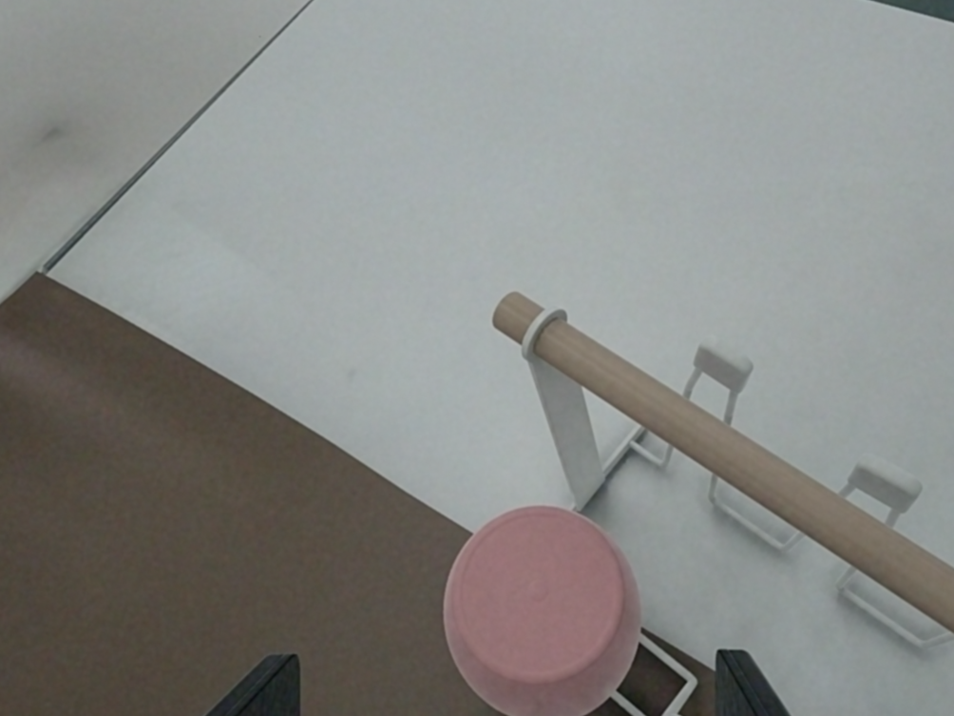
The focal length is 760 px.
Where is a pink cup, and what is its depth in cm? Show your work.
Location: (535, 649)
Edges: (443, 614), (641, 614)
Size in the image = 641 - 443 = 198 px
Actual size: about 6.4 cm
Distance = focal length * actual size / size in the image = 760 * 6.4 / 198 = 24.6 cm
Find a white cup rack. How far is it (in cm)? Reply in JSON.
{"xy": [925, 578], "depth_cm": 20.0}
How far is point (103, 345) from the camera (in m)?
0.490
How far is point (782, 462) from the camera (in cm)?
22.0
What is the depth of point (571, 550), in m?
0.239
